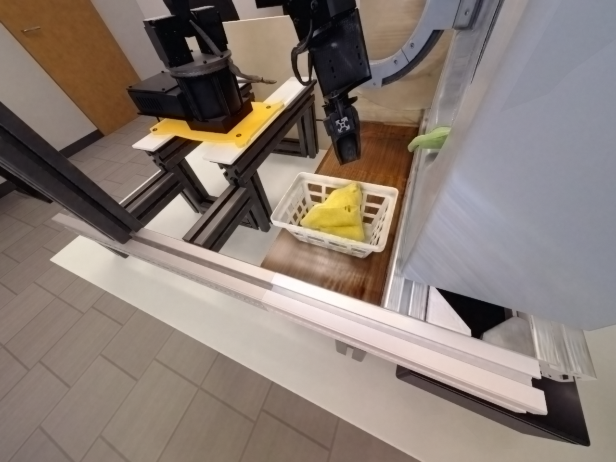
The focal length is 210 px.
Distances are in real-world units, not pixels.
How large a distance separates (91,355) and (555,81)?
175.6 cm

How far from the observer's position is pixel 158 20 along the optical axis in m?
0.26

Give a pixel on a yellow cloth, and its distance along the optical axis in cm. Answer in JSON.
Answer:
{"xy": [332, 216], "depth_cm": 30.4}

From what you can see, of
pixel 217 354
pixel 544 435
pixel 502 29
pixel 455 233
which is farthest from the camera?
pixel 217 354

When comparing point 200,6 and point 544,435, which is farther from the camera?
point 200,6

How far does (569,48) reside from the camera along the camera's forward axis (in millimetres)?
74

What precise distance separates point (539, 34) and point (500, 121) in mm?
30

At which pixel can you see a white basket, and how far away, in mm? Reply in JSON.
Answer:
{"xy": [308, 236], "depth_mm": 329}

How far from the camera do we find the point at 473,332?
233mm

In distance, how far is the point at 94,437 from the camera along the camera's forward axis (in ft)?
2.98

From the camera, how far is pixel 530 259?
0.489 ft

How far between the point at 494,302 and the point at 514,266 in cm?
6.5

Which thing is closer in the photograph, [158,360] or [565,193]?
[565,193]

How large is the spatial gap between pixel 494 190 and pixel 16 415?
6.290 ft

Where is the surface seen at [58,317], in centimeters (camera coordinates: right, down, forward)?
(-148.9, 51.8, 127.9)

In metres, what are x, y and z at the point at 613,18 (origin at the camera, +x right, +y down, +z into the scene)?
(0.095, -0.066, 0.067)

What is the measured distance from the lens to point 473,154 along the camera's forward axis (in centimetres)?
11.2

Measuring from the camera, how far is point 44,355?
45.34 inches

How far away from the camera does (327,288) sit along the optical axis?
27.7 cm
